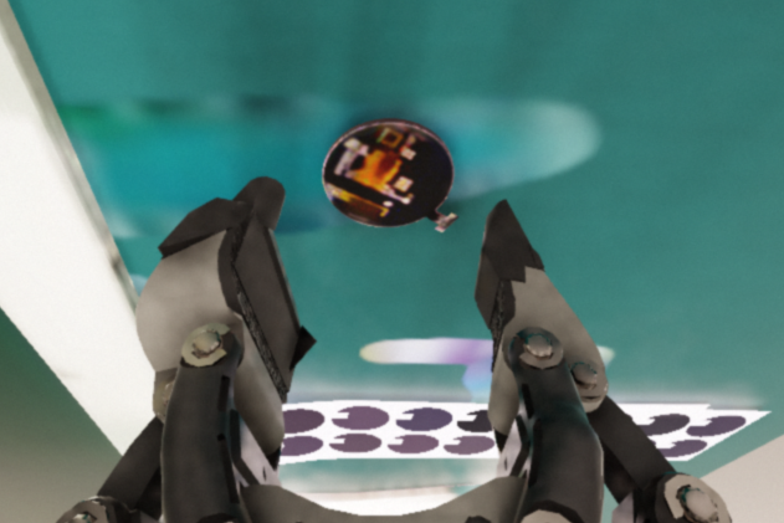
The off-center distance of the surface at (454, 430) from the gripper centerline is 2 in right.
The left-right offset of the surface at (441, 449) with respect to the end effector is 2 in right.
Distance from the fingertips to the round circuit disc located at (393, 169): 1 in.
The camera depth at the surface at (441, 449) is 13 in.
